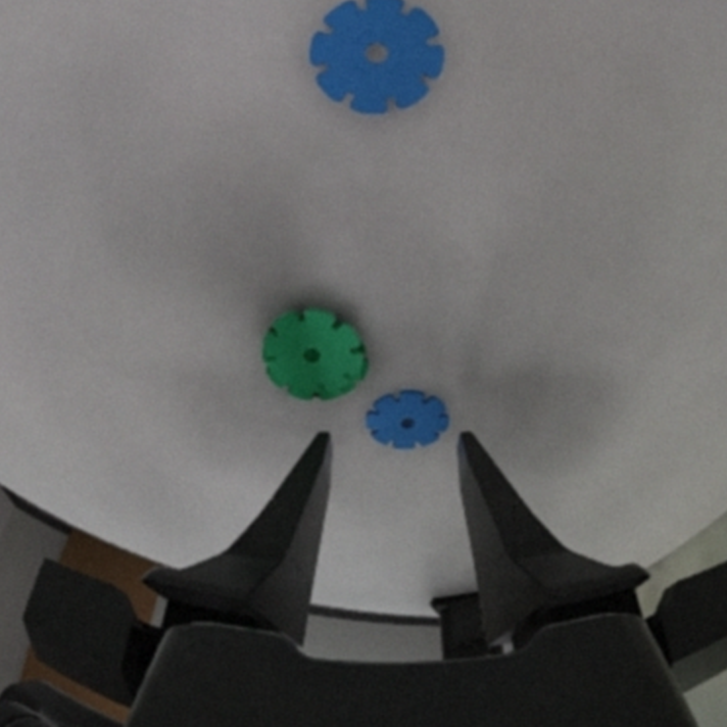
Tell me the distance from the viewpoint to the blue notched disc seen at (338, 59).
approximately 3 in
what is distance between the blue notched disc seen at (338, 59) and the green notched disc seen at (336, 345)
approximately 3 in
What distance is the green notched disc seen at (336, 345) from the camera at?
approximately 5 in
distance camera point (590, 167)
approximately 3 in
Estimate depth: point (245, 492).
approximately 8 in
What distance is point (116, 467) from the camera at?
approximately 8 in
